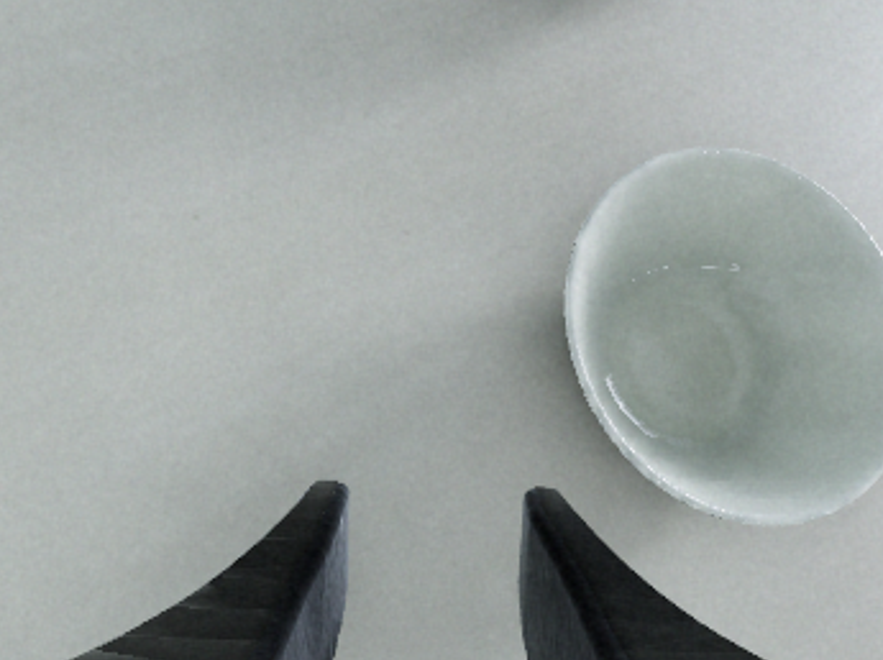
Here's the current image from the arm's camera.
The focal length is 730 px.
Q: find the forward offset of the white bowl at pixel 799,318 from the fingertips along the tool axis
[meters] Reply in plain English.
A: 0.160 meters or so.
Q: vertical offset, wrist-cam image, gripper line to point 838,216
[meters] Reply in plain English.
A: Moving 0.030 meters up aligns it.
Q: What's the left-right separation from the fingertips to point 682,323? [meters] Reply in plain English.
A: Should be 0.097 meters right.
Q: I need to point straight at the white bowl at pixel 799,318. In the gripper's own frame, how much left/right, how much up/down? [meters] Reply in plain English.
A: Shift 0.143 meters right and 0.012 meters down.
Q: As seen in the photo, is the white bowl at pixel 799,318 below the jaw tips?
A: No.
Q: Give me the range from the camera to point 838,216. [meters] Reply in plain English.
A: That's 0.268 meters.
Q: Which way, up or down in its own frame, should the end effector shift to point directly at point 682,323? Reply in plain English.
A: Shift down.
